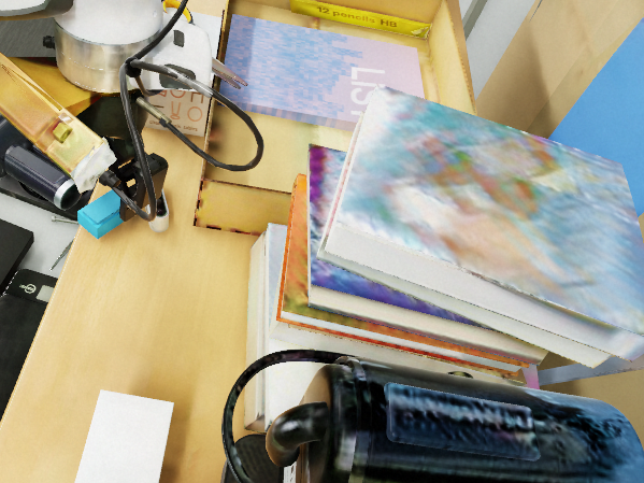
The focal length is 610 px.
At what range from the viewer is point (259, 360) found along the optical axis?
1.314 ft

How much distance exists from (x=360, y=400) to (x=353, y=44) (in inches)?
28.98

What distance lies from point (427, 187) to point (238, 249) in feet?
0.926

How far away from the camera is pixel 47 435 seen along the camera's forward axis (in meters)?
0.502

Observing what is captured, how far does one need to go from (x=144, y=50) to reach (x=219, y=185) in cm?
20.6

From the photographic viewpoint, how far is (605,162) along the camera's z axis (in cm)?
55.1

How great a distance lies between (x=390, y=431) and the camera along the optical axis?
13.68 inches

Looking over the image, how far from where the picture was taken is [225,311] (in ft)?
2.073

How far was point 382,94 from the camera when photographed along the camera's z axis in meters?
0.533

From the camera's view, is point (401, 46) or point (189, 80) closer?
point (189, 80)

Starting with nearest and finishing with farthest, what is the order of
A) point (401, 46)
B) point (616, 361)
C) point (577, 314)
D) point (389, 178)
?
point (577, 314) < point (389, 178) < point (616, 361) < point (401, 46)

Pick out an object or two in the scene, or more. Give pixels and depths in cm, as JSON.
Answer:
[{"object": "orange book", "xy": [295, 299], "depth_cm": 48.9}, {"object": "white box", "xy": [117, 424], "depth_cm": 40.5}, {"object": "black cylinder", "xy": [367, 445], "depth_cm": 34.4}, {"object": "yellow pencil box", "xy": [342, 15], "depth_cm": 102.5}]

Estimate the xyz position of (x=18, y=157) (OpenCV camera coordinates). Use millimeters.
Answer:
(-423, -118, 805)

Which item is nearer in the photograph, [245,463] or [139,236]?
[245,463]

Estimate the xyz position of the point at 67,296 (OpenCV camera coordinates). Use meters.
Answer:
(-0.259, 0.056, 0.589)

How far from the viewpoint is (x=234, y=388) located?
0.383m

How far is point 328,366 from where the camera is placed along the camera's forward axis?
0.393 metres

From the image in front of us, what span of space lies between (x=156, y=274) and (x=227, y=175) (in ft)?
0.572
